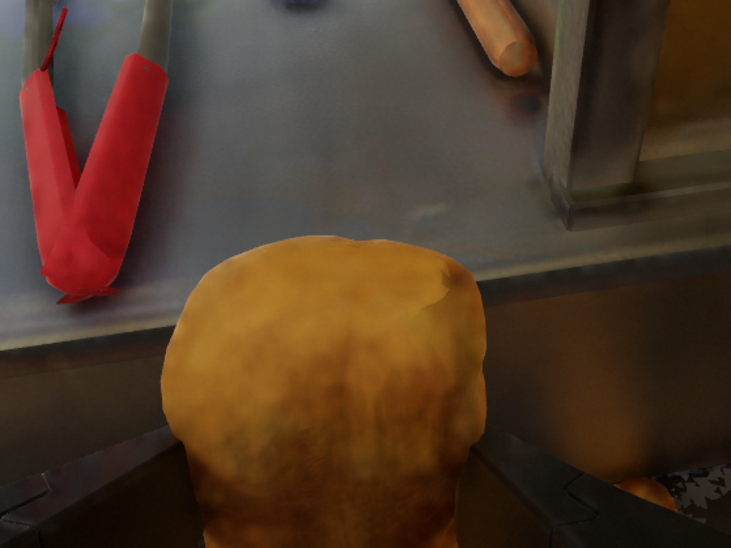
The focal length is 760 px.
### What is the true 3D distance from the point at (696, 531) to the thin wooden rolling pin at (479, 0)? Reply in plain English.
~306 mm

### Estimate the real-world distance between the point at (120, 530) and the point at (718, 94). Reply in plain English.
Straight line: 236 mm.

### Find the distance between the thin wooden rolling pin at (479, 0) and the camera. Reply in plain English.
337 mm from the camera.

